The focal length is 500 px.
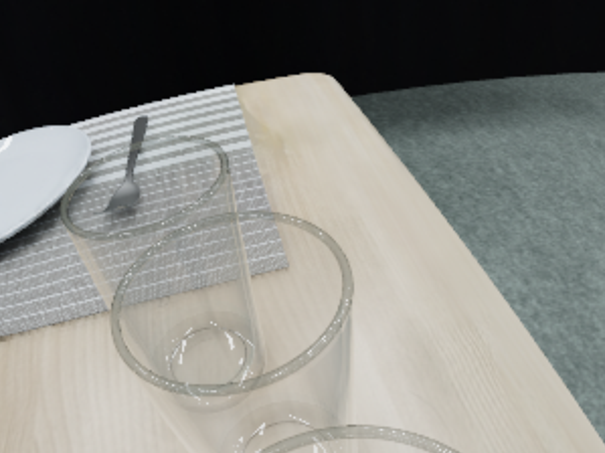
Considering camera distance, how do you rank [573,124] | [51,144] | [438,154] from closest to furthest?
[51,144] → [438,154] → [573,124]

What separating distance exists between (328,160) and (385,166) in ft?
0.145

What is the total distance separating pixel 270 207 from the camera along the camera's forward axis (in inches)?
13.30

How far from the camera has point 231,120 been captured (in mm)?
454

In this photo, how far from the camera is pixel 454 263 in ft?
0.915

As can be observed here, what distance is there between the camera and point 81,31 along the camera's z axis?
114.4 centimetres

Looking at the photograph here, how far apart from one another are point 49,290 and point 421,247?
23.8cm

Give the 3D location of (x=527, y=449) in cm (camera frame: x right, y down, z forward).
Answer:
(9.4, 9.5, 18.3)

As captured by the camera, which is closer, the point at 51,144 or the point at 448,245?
the point at 448,245

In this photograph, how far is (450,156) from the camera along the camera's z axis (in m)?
1.512

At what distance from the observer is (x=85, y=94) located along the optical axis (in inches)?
49.16

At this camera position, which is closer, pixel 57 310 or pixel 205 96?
pixel 57 310

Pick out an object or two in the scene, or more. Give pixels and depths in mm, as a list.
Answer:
- clear glass tumbler (239, 320): 171 mm

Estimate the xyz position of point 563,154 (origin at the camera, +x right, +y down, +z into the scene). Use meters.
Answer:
(0.849, -0.252, 1.481)

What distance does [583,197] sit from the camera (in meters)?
1.291

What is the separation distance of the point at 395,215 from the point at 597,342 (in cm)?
83.2

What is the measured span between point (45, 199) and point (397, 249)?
277 mm

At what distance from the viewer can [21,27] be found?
3.611ft
